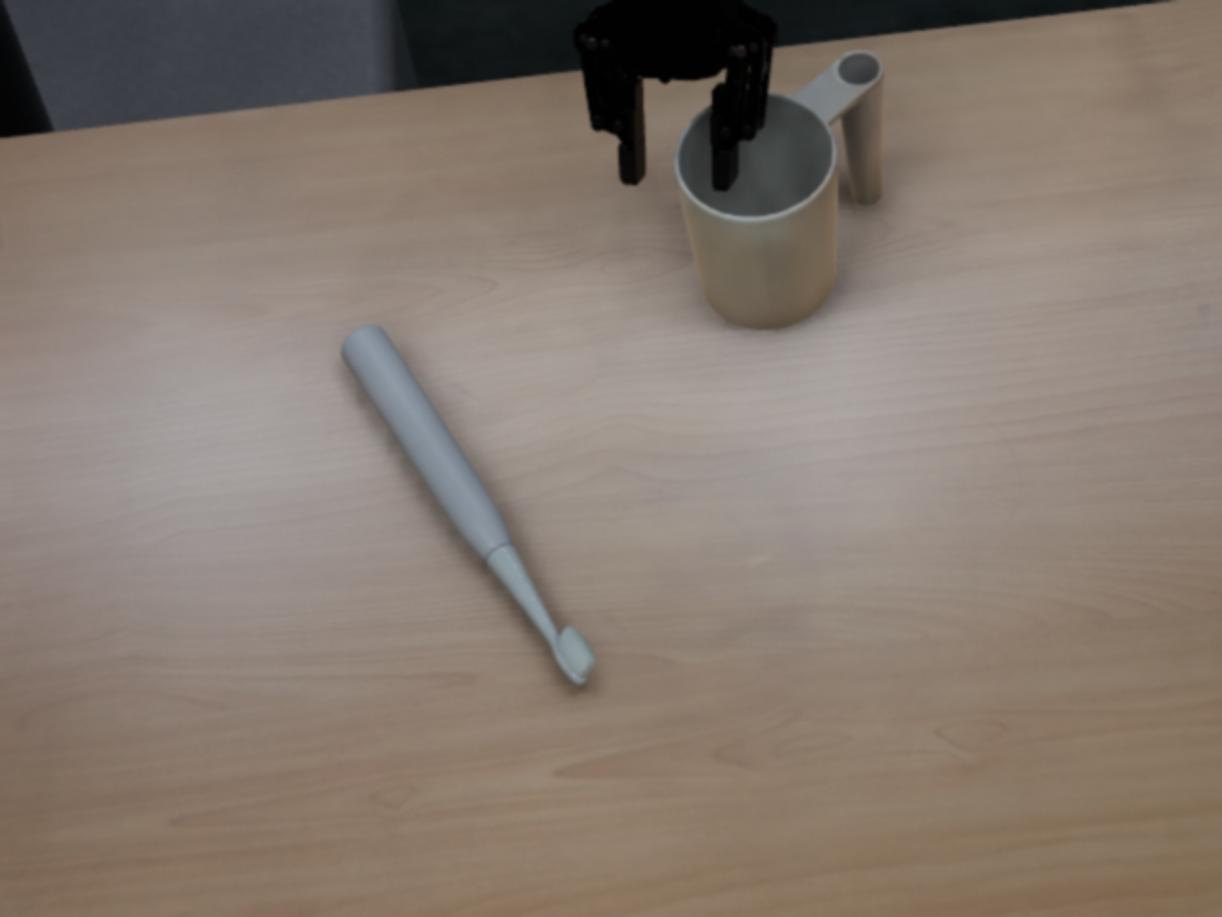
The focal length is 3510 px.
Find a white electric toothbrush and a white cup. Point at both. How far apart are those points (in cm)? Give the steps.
White electric toothbrush: at (415, 415), depth ≈ 164.2 cm
White cup: at (764, 220), depth ≈ 159.2 cm
Difference in the image plane ≈ 18.4 cm
Depth difference = 164.2 − 159.2 = 5.0 cm
Total distance = √(difference in the image plane² + depth difference²) = √(18.4² + 5.0²) = 19.1 cm
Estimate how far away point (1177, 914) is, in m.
1.483
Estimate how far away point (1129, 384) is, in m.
1.634
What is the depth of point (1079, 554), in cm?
158.7
